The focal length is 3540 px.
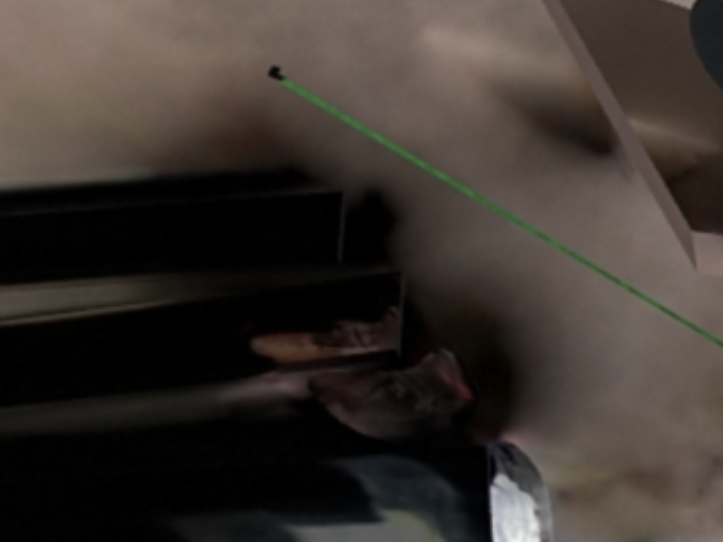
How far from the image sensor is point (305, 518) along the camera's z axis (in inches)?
124.21

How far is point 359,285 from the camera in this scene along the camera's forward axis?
3.361 m

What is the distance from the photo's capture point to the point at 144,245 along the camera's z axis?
3.421 m

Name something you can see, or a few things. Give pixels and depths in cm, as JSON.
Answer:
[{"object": "flat brownish-grey block", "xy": [672, 117], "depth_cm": 334.1}]

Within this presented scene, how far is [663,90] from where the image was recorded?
335.8 centimetres

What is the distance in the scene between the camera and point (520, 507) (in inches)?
123.93

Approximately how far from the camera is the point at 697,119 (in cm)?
333.5
